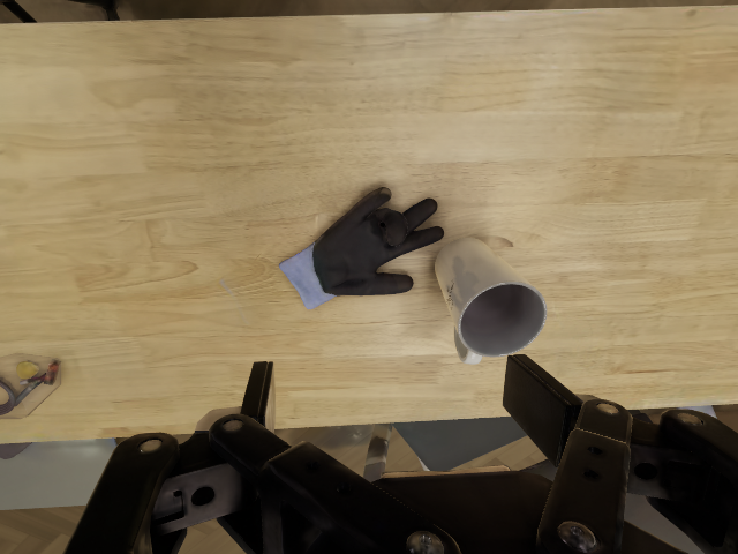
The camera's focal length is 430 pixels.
So how far away from us is the spot at (x=279, y=423) in this picture in centimeters?
Roughly 61.5 centimetres.

What is the distance between the camera and the white mug at (x=497, y=317) in centimeters?
Roughly 47.4 centimetres.

Find the depth of the spot at (x=201, y=209). Answer in centimeters.
Roughly 46.2 centimetres.

Is the spot at (x=467, y=343) at less than 20 centimetres from the camera?
No.

How far away from the viewer does the black glove at (x=340, y=251) sit in centimeters?
Roughly 48.7 centimetres.

Where along the depth axis is the spot at (x=480, y=5), counting from the camera in centimeters?
Roughly 99.8 centimetres.

